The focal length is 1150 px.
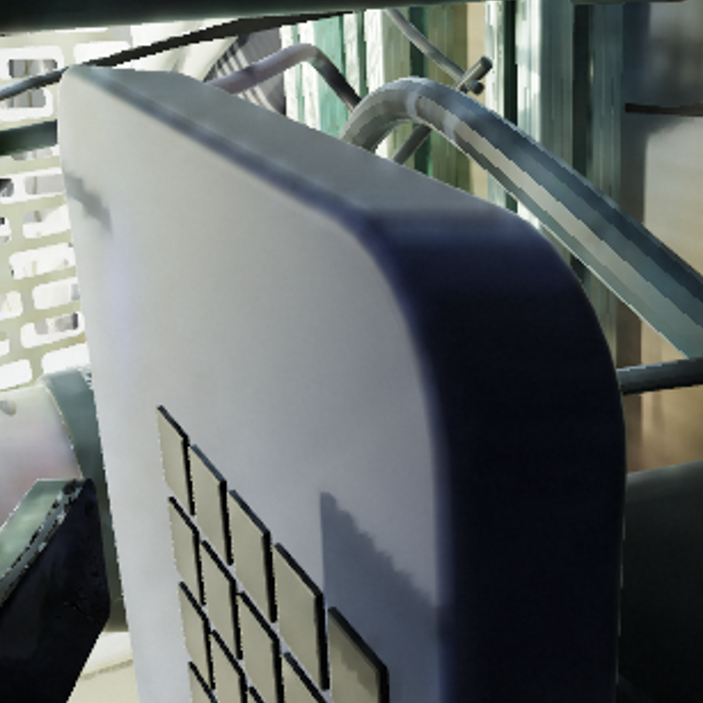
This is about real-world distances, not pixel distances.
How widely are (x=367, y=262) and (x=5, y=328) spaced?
3.115 ft

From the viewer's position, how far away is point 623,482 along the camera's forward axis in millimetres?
125

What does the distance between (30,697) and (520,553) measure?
0.057 m

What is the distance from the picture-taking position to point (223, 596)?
19.9cm

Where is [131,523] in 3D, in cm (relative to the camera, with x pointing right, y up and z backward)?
(-4.9, -3.9, -26.6)

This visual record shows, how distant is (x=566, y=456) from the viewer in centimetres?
12.0

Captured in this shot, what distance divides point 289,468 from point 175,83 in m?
0.093

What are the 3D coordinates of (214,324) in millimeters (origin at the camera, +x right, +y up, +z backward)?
(-20, 4, -176)

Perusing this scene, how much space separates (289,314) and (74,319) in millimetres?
1348

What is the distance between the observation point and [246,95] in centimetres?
83.3

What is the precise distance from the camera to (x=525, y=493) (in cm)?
11.9

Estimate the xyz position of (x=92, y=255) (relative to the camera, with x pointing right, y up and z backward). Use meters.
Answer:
(-0.053, 0.020, -0.245)

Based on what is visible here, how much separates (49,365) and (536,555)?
1.312 metres

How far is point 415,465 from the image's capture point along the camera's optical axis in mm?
120

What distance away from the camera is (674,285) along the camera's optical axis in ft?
0.953

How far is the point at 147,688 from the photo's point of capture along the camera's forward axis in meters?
0.291

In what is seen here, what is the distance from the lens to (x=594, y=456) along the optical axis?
0.121 m
